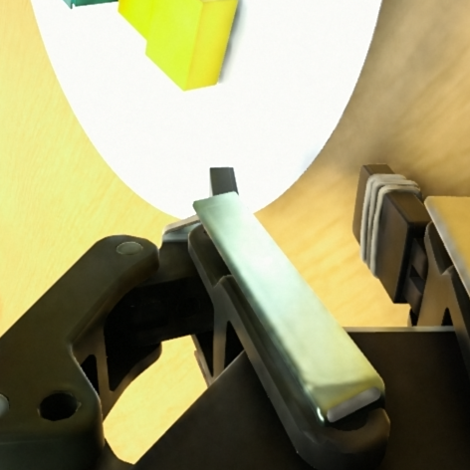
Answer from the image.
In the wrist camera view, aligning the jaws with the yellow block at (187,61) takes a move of 30 millimetres left and 25 millimetres up.
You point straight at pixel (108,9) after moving 64 millimetres left and 30 millimetres up.
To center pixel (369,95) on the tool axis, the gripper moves 20 millimetres right and 25 millimetres up.
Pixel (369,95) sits 35 millimetres from the gripper's fingertips.
